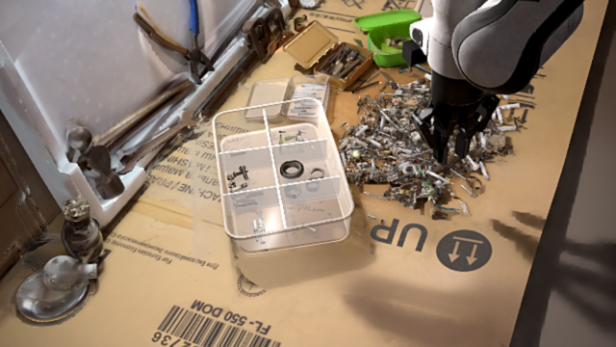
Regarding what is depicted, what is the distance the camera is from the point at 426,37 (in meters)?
0.927

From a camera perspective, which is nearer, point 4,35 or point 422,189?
point 4,35

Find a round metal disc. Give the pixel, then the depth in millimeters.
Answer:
(52,304), 1000 millimeters

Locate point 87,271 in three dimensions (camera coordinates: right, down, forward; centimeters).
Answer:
(-31.6, 14.0, 101.0)

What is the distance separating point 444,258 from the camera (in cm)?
102.2

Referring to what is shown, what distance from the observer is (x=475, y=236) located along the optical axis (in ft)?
3.443

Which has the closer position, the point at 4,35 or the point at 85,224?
the point at 4,35

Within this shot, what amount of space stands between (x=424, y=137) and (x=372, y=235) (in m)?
0.174

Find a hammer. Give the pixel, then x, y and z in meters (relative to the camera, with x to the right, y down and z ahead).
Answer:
(98,171), at (-0.320, -0.004, 1.079)

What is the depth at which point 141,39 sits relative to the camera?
118.6cm

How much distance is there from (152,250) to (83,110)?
9.49 inches

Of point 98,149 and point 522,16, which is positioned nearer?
point 522,16

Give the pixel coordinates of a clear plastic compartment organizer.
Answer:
(324,212)

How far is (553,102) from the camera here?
1.276m

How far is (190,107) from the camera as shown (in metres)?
1.270

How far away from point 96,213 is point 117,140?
12.8cm

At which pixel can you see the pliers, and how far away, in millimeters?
(159, 40), 1211 millimeters

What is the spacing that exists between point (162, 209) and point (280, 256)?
8.65 inches

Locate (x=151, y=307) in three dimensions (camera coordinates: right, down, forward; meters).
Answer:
(-0.219, 0.188, 0.990)

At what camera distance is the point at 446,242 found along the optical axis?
1.045 m

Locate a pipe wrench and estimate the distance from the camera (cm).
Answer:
[255,43], 138.2 cm

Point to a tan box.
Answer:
(317, 35)

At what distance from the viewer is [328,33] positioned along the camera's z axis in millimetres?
1417
